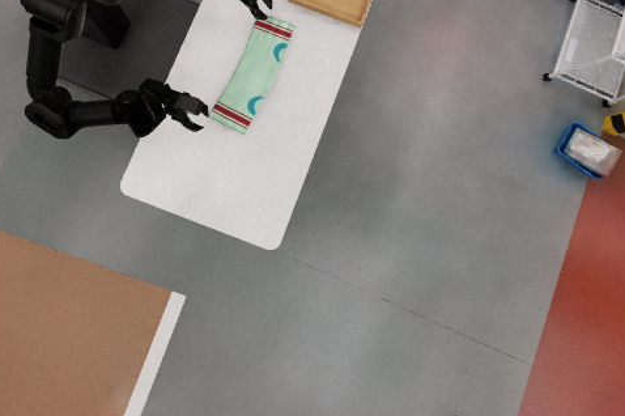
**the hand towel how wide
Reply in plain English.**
About 0.14 m.

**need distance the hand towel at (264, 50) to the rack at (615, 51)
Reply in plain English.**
Around 1.72 m, point to point.

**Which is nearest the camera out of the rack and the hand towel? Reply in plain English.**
The hand towel is in front.

